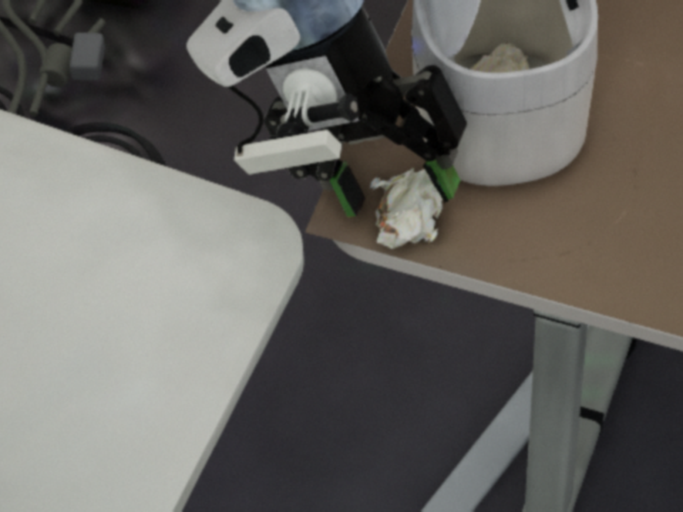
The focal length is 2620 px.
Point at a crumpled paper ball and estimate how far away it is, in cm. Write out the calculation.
Position in the image: (399, 206)
Edges: (403, 173), (412, 242)
Size in the image = √((412 - 403)² + (242 - 173)²) = 70 px
Physical size ≈ 5.4 cm
Depth = focal length · physical size / size in the image = 2620 · 5.4 / 70 = 202.1 cm
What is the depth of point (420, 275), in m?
1.986
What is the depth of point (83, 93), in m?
3.209
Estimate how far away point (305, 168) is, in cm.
196.6
